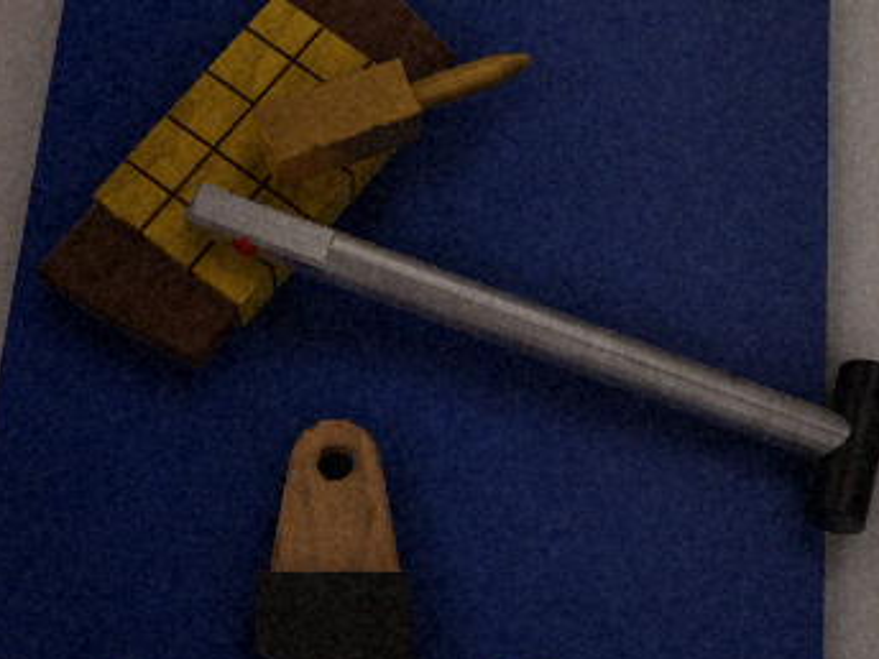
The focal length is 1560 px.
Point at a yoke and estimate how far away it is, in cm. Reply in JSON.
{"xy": [341, 639], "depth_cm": 22.3}
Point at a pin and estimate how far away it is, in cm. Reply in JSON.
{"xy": [384, 103], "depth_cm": 23.7}
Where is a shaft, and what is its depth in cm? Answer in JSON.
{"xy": [859, 402], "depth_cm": 23.7}
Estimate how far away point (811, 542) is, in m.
0.24
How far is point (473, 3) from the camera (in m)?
0.27
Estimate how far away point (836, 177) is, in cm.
26.0
